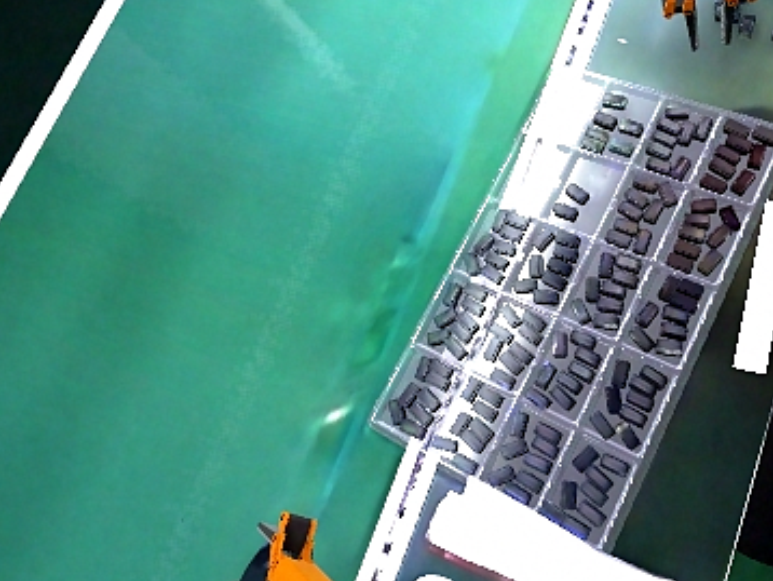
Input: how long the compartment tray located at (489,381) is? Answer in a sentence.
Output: Lengthwise, the compartment tray located at (489,381) comes in at around 48.4cm.
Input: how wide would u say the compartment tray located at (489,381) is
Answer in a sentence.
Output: The real width of the compartment tray located at (489,381) is about 29.3cm.
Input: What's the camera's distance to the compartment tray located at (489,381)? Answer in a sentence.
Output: Seen from the camera, the compartment tray located at (489,381) lies at a depth of 80.7cm.
